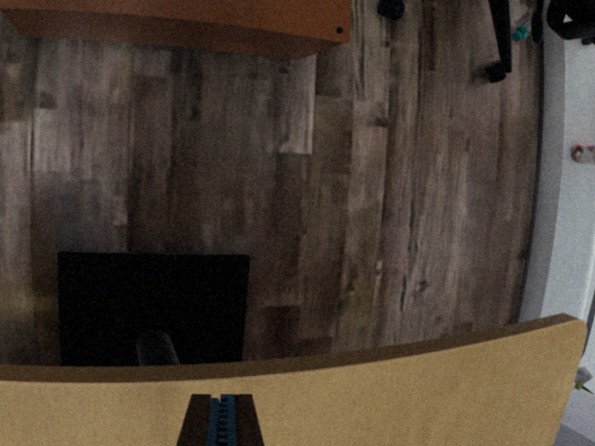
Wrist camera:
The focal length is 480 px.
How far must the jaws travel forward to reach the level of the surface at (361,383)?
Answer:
15.3 cm
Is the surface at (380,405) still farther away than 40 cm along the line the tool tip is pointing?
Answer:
no
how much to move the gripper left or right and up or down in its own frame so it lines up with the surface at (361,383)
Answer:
right by 8.7 cm, then down by 4.1 cm
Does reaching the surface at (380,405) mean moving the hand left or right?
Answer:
right
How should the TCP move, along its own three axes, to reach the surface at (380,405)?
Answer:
right by 10.4 cm, then down by 6.1 cm, then forward by 16.2 cm
